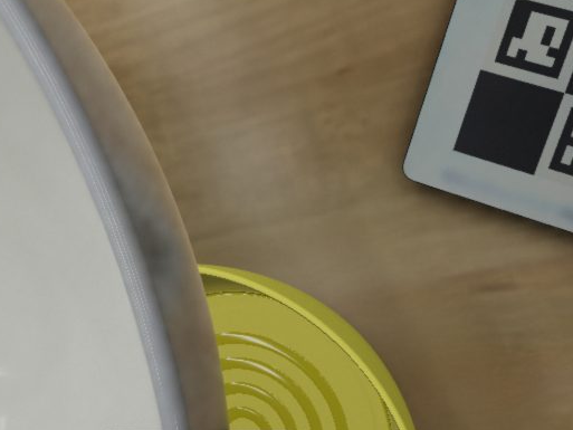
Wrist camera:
> Which of pixel (383, 189) and pixel (124, 392) is at the greater distance from the camera?
Pixel (383, 189) is farther.
> Relative to the camera, is pixel (254, 32) nearer than pixel (32, 350)?
No
> distance camera pixel (196, 365)
Answer in centimetres.
Somewhere near 7.8 centimeters.
